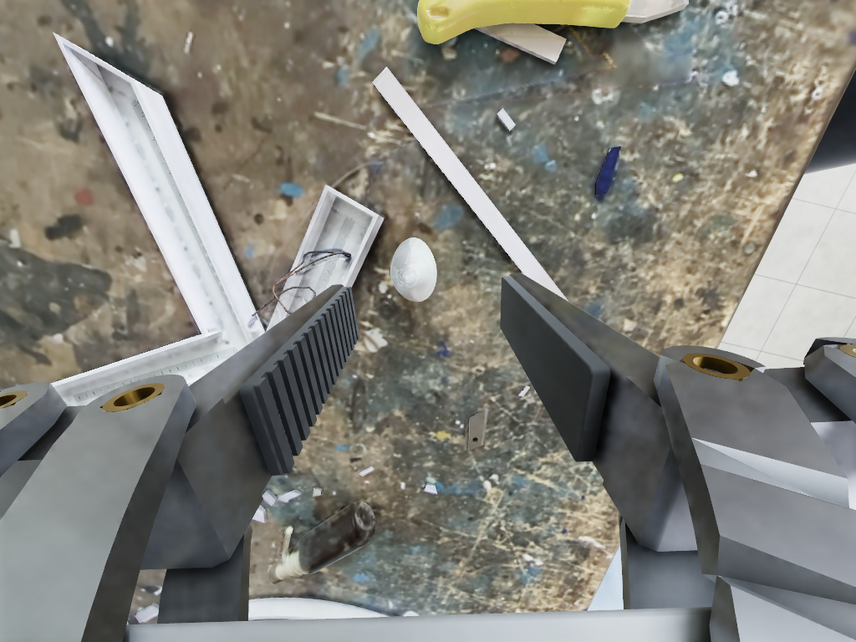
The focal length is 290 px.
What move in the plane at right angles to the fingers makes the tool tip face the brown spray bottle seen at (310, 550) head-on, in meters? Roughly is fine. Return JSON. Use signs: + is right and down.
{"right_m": -0.11, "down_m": 0.27}
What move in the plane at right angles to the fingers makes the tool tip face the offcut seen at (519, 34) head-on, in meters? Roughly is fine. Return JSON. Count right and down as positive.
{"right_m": 0.06, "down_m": -0.14}
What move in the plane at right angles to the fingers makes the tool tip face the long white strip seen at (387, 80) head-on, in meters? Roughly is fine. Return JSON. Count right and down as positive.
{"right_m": -0.03, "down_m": -0.12}
